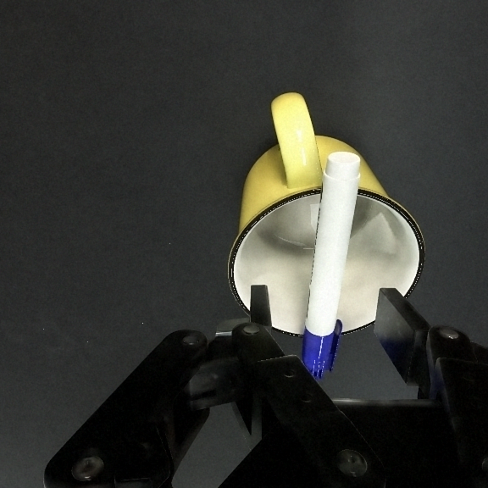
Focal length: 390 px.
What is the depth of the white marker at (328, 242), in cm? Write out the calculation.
Physical size ≈ 1.4 cm
Edge pixels: (315, 241), (348, 245)
Apparent size = √((348 − 315)² + (245 − 241)²) = 33 px
Distance = focal length × physical size / apparent size = 390 × 1.4 / 33 = 16.5 cm
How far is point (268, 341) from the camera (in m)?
0.117
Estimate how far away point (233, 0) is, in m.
0.206
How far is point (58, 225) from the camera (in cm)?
29.2
